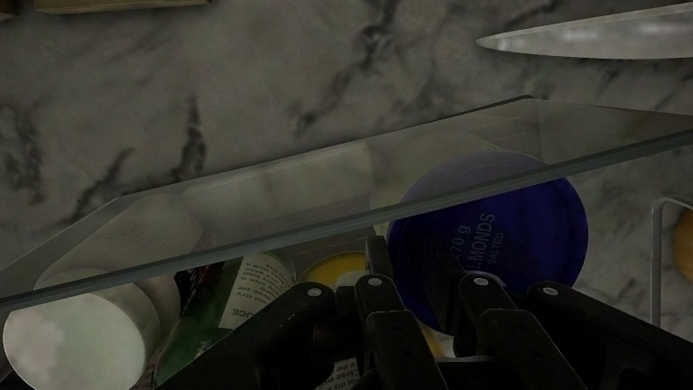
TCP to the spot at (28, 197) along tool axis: 70 mm.
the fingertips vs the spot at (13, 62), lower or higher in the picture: Lower.
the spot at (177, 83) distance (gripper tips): 146 mm.
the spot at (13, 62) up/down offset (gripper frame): Up by 77 mm.
